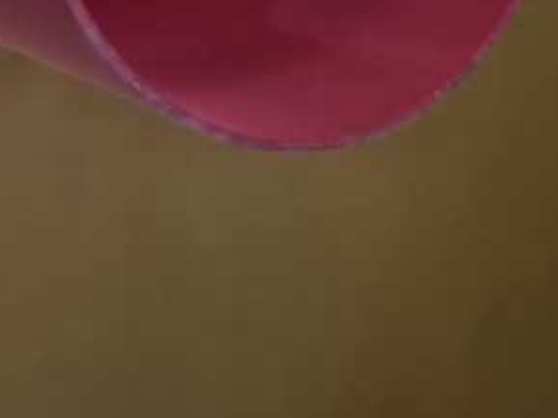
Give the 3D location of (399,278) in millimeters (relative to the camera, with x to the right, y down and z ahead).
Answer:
(19, 11, 431)

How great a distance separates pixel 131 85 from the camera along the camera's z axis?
0.31m

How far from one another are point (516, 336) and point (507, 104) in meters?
0.04

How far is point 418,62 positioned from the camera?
33.6 cm

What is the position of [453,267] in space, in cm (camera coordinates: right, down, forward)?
(2.8, 0.9, 43.7)

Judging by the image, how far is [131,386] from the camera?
0.41 metres

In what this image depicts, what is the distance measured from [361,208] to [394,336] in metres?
0.02

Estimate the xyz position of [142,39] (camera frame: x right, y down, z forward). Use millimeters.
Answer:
(-18, -23, 367)

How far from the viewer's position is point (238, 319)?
0.41 meters

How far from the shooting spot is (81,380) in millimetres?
400

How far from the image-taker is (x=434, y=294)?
0.43 metres

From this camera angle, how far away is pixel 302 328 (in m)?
0.42

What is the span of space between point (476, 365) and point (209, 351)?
0.169 ft

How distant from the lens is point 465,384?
0.44 m

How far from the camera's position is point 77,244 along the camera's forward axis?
39.8cm
